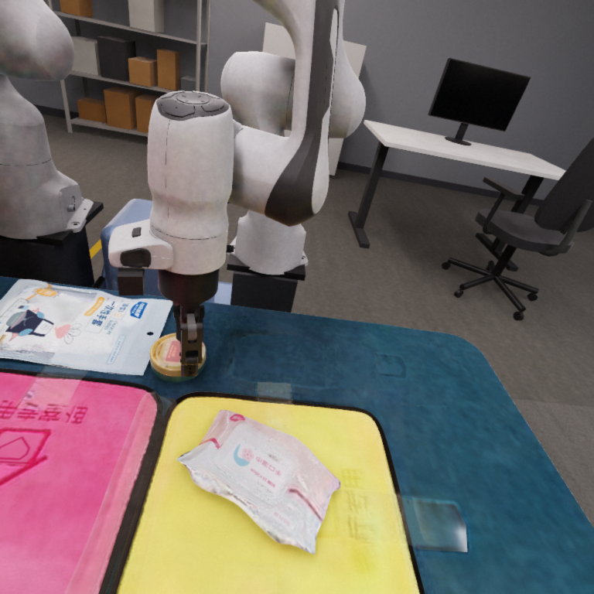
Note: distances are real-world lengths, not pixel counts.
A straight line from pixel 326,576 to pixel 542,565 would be 253 mm long.
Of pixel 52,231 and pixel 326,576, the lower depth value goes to pixel 326,576.
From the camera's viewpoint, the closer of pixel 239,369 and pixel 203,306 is pixel 203,306.
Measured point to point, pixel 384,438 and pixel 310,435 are 103 mm apart.
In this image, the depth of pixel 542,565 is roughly 405 mm.
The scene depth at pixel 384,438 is 495 mm.
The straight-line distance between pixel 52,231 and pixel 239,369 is 511 mm.
